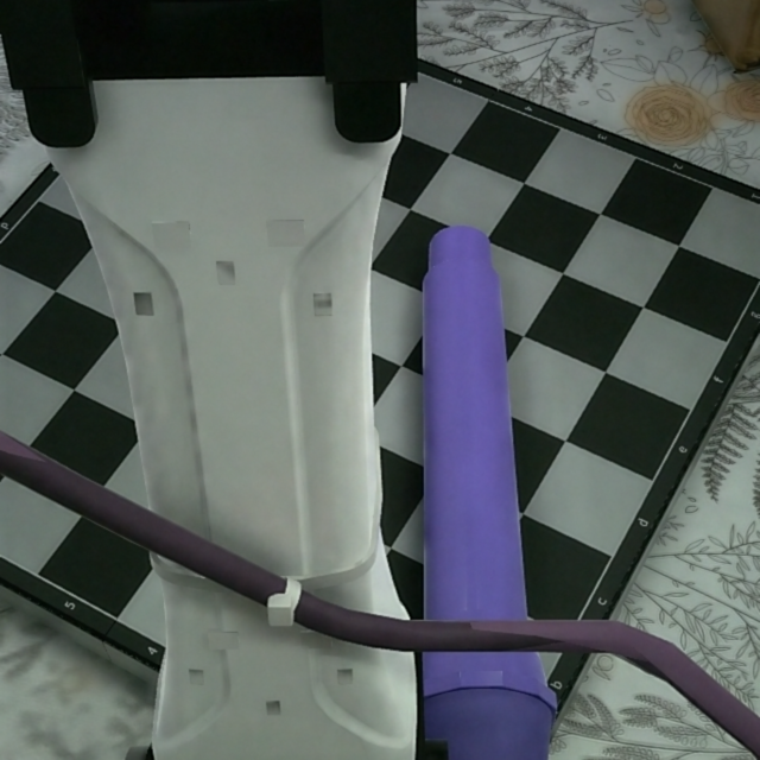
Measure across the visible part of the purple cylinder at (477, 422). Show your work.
Actual span ≈ 3.2 cm
Endpoints: (424, 423), (511, 422)
Apparent span = √((511 - 424)² + (423 - 422)²) = 87 px
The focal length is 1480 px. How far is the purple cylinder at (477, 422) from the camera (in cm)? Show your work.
Depth = focal length · actual span / apparent span = 1480 · 3.2 / 87 = 54.4 cm
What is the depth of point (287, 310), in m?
0.27
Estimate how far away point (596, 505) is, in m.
0.55
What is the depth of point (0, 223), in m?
0.63
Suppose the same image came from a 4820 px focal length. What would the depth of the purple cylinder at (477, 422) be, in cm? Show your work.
Depth = focal length · actual span / apparent span = 4820 · 3.2 / 87 = 177.3 cm
